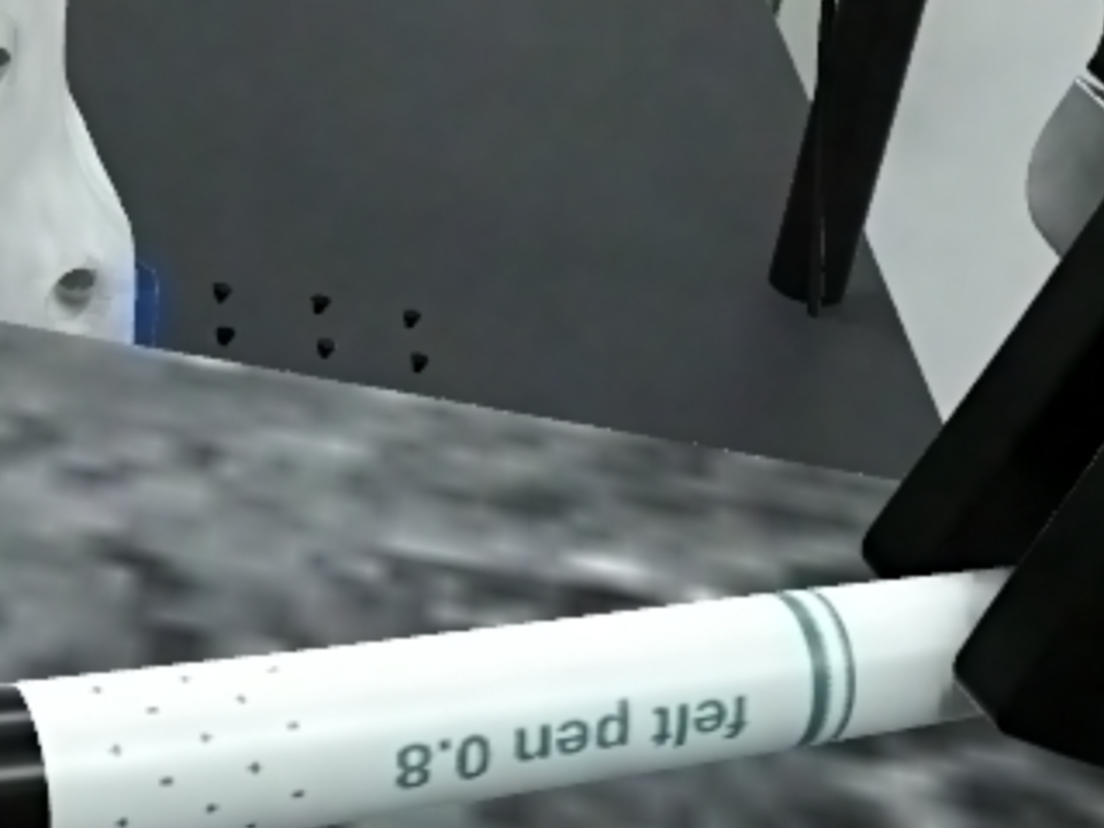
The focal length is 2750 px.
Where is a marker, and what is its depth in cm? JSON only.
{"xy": [305, 771], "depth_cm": 17.4}
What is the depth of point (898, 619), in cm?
19.4
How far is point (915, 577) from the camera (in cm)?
19.9
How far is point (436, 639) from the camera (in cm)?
18.2
